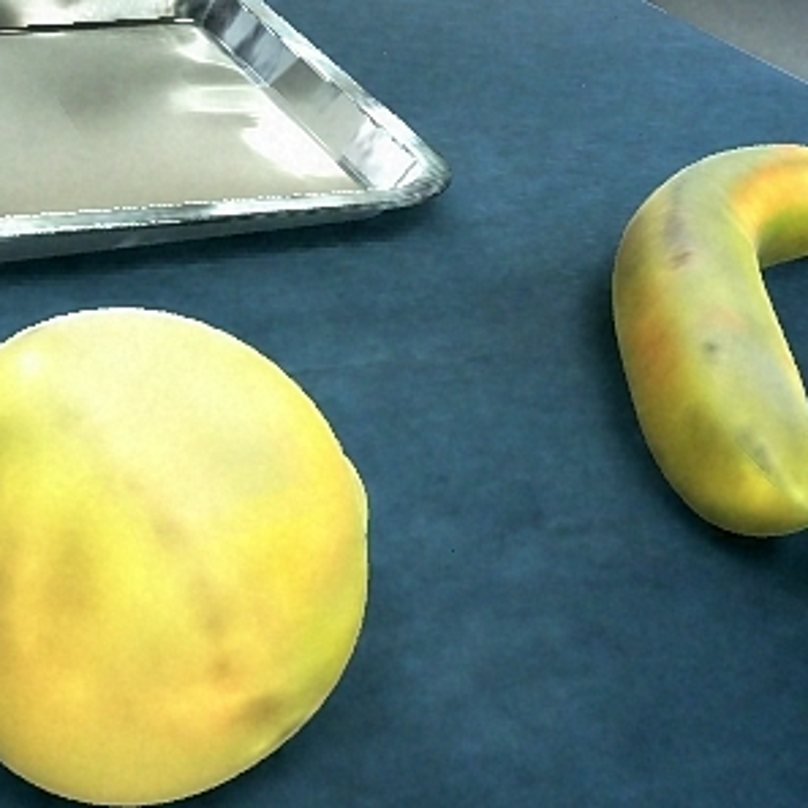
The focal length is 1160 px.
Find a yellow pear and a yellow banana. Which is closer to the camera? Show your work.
Yellow pear: pixel (180, 583), depth ≈ 14.9 cm
Yellow banana: pixel (746, 425), depth ≈ 23.6 cm
Depths: 14.9 < 23.6
Answer: yellow pear
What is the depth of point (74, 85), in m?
0.450
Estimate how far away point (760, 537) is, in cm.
25.1
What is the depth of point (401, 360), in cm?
30.2
